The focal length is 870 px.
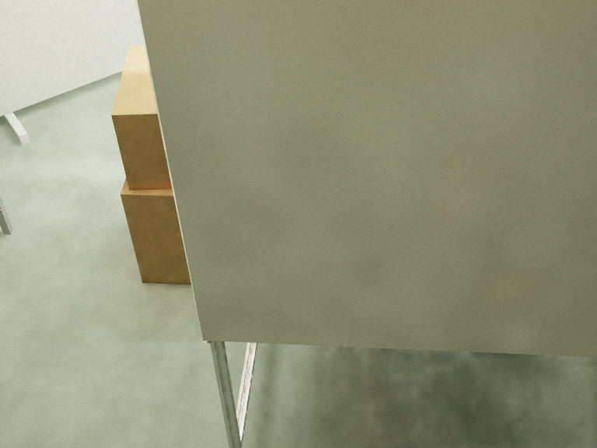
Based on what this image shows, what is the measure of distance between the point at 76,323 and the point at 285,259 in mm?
1479

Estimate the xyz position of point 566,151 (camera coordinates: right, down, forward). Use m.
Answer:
(0.503, -0.137, 1.635)

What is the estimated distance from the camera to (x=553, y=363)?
291.8cm

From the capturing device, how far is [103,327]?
3.117 metres

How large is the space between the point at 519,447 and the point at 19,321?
5.875ft

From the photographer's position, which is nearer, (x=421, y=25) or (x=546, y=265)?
(x=421, y=25)

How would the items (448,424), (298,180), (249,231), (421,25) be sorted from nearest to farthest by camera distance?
(421,25) < (298,180) < (249,231) < (448,424)

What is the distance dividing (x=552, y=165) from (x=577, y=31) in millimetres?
293

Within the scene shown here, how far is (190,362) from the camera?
2.990 metres

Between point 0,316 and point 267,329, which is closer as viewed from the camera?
point 267,329

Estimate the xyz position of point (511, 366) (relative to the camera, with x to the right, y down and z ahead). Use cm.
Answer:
(71.3, 47.8, 291.6)

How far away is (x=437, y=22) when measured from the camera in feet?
4.823

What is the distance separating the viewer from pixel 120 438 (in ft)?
9.134

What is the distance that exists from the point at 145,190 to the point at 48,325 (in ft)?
2.092

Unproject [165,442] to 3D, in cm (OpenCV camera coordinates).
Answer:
(-42.1, 69.6, 276.4)

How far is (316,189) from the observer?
1757 millimetres

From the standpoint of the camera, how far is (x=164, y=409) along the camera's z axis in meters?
2.855

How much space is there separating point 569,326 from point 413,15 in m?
0.888

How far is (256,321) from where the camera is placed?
6.785ft

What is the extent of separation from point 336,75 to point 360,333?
73.3 centimetres

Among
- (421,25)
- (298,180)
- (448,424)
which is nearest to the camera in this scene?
(421,25)

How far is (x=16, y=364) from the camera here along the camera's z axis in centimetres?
301.7

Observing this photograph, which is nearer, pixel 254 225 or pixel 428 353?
pixel 254 225
